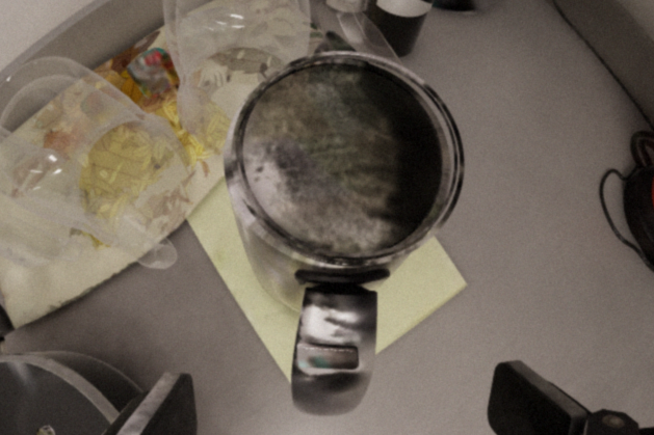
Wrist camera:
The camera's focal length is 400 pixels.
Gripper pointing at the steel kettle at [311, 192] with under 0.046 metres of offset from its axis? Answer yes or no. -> no
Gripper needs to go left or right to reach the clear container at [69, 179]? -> left
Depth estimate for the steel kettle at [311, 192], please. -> 0.181 metres
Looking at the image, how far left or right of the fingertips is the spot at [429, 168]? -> 0.050 metres right
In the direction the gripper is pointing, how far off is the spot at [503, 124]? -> 0.341 metres
